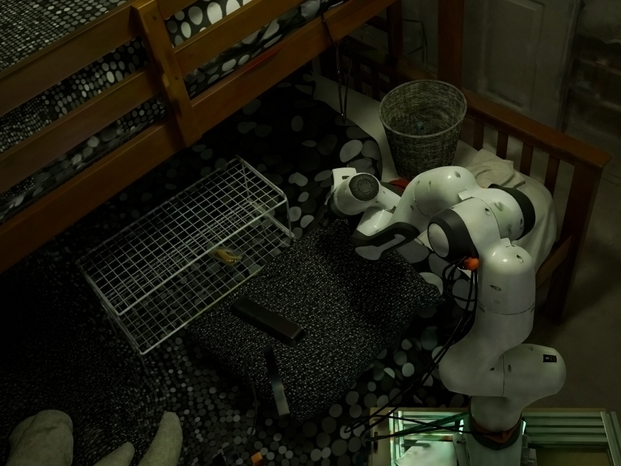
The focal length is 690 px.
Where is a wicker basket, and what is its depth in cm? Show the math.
Position in the image: (404, 141)
Opposite edges: (386, 138), (465, 114)
Size in the image = sqrt((465 - 386)^2 + (138 - 114)^2) = 83 px
Real size: about 25.6 cm
Distance = focal length * real size / size in the image = 690 * 25.6 / 83 = 212.8 cm
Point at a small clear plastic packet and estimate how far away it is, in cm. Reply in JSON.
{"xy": [223, 252], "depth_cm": 199.2}
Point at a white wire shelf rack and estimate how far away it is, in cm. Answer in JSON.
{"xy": [273, 221], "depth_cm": 210.9}
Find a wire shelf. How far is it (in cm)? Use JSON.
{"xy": [95, 287], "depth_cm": 178.7}
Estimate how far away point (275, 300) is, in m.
1.920
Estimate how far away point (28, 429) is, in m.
1.760
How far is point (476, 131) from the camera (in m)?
2.470
